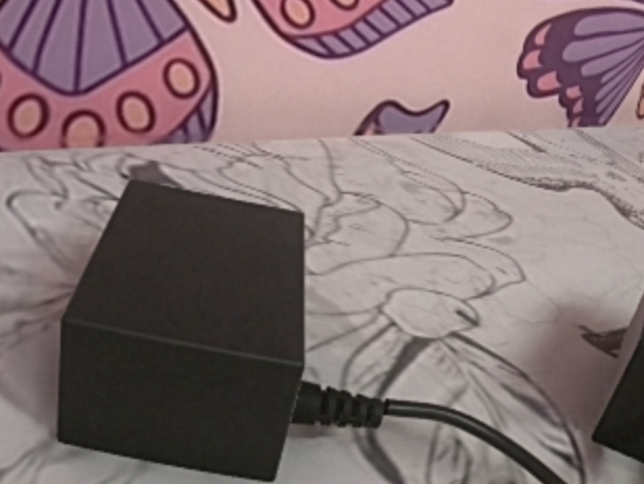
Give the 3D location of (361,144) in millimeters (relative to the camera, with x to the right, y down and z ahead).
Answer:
(13, -33, 261)

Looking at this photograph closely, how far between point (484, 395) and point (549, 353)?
2.7 cm

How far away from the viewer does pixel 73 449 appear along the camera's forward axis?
0.112m

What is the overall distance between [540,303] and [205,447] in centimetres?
10.4

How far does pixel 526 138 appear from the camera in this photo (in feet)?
1.027

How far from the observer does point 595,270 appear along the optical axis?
0.211m

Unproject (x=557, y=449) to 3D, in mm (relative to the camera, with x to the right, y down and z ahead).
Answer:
(43, 39, 137)

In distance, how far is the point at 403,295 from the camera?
0.177 meters

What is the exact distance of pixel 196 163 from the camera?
0.217 metres

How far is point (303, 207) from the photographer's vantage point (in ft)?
0.678

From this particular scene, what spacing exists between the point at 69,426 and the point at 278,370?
0.110 feet

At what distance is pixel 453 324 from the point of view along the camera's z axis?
0.558 ft

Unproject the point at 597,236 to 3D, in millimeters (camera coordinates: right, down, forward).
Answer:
(86, -1, 234)

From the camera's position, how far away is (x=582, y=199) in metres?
0.262

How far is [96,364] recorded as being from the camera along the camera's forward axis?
0.344 ft

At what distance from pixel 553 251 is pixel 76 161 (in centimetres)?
13.5

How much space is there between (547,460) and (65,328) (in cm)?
8.7
